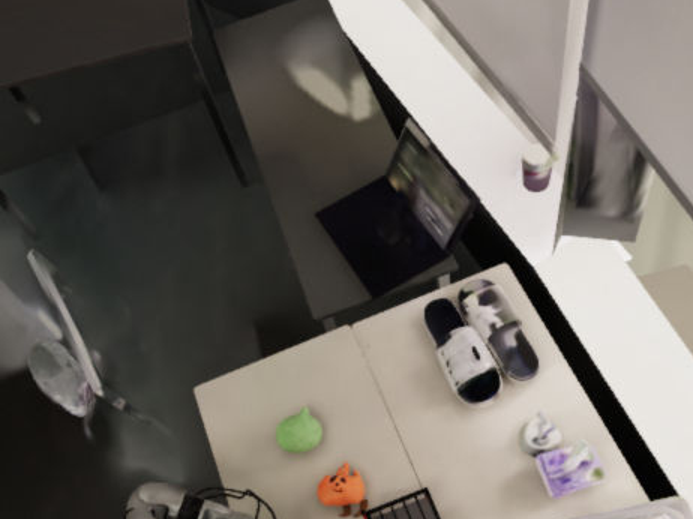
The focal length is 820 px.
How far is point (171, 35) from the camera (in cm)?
247.6
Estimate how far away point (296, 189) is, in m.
2.34
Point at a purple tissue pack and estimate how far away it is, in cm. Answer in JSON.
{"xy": [561, 482], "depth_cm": 160.3}
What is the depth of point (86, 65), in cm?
249.3
